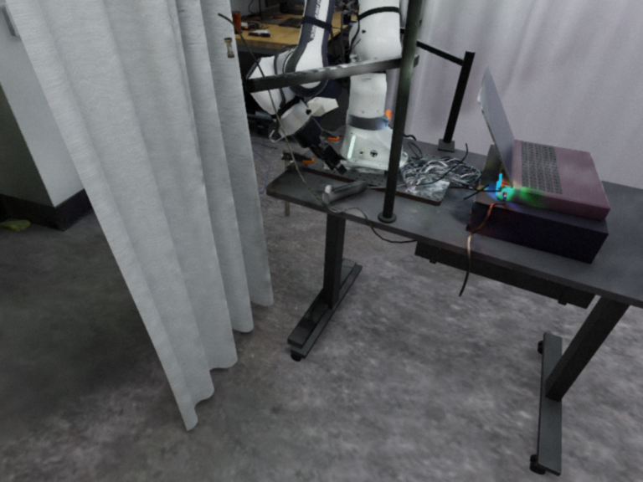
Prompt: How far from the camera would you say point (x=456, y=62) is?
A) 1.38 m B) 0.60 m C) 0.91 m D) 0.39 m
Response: A

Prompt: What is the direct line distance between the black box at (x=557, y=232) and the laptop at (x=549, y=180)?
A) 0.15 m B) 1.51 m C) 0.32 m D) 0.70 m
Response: A

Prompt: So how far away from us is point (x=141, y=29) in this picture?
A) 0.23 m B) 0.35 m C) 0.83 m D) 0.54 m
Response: C

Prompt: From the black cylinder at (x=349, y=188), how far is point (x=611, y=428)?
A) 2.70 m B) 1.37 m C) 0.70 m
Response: B

